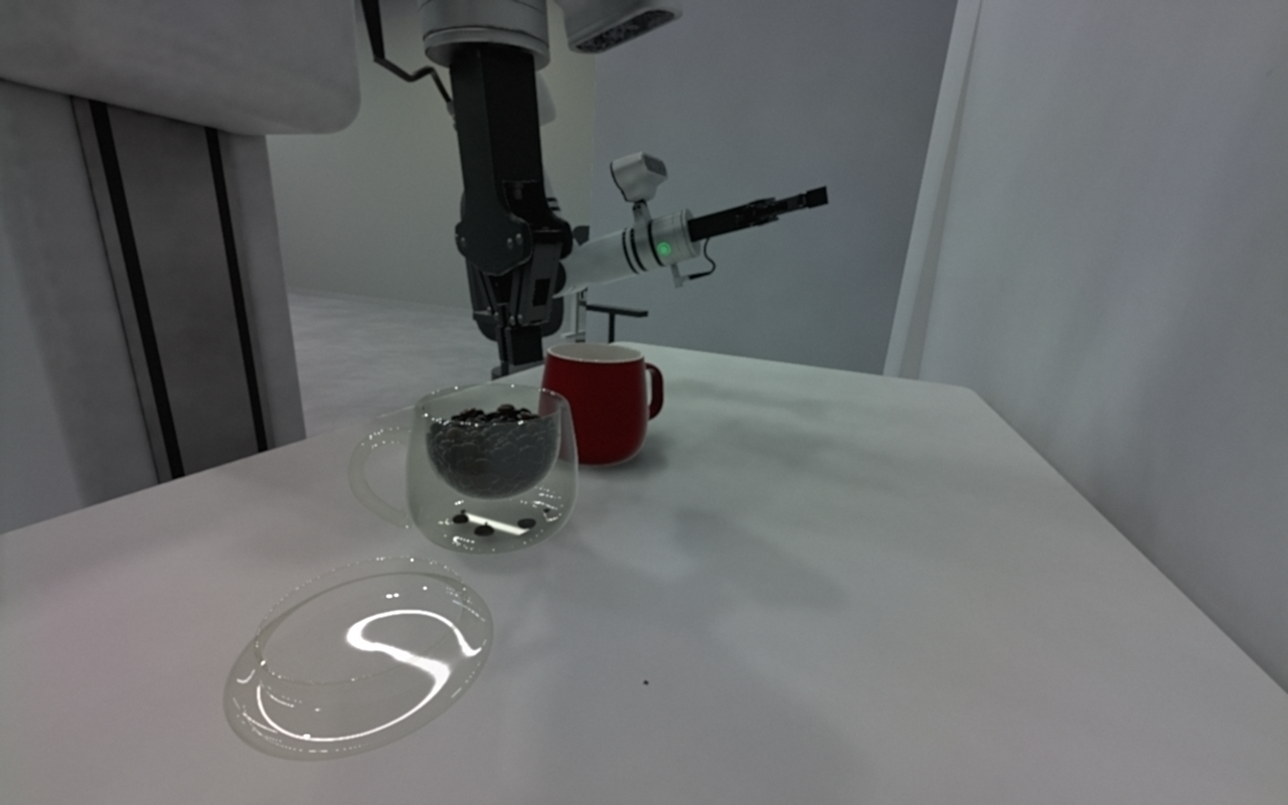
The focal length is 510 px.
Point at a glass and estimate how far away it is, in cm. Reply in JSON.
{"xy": [530, 472], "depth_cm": 26.2}
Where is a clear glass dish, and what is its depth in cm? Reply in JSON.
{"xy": [285, 700], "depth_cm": 16.5}
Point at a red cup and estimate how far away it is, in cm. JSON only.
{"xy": [620, 420], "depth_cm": 38.7}
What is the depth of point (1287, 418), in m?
0.264
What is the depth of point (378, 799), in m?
0.154
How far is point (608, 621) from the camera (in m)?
0.235
